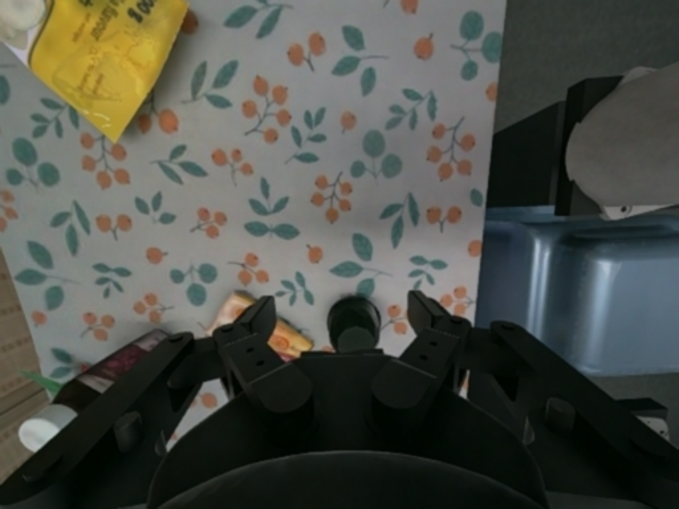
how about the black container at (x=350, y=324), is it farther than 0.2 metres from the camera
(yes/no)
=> Yes.
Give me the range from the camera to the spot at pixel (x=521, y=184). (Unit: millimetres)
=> 377 millimetres.
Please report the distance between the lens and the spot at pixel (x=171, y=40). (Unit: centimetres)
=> 25.9 centimetres.
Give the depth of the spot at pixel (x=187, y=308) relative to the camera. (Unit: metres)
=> 0.357 metres.
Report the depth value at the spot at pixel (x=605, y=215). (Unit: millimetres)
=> 312 millimetres.
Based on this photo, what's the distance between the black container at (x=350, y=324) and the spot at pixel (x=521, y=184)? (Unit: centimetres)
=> 36.8 centimetres.
